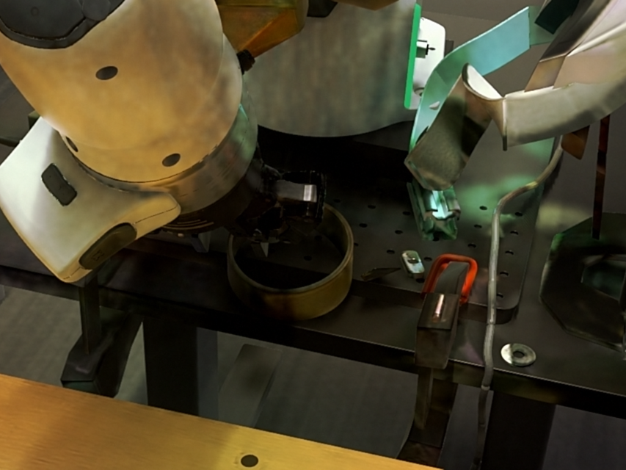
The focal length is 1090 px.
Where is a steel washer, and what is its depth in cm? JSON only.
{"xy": [530, 353], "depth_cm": 67.1}
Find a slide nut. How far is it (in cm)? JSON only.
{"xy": [412, 266], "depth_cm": 71.6}
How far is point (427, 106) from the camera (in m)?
0.793
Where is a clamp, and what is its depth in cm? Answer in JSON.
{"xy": [434, 349], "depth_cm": 63.2}
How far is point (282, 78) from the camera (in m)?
0.763
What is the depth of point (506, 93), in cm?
94.0
